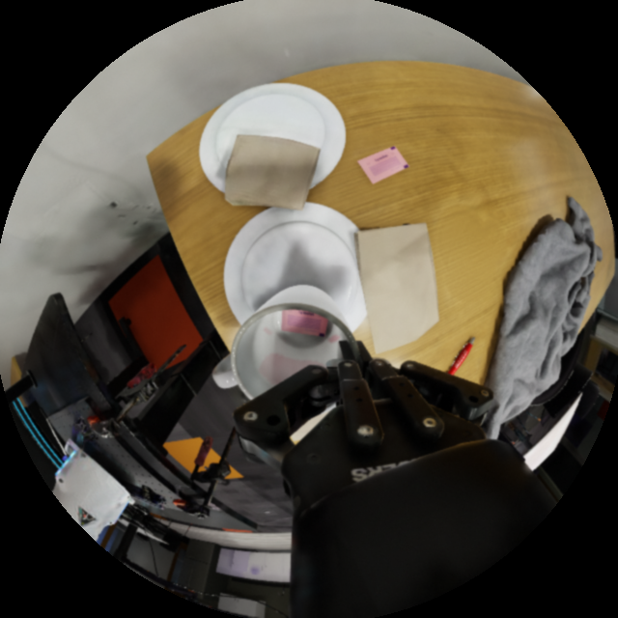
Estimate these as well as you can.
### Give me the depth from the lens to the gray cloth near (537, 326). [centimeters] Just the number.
22.9

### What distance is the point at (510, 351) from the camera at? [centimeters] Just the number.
25.1

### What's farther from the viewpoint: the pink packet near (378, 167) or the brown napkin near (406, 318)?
brown napkin

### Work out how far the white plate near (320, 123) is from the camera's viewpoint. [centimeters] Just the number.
19.4

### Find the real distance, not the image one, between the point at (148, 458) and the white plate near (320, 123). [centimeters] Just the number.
52.8

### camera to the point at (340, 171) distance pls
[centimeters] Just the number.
22.3

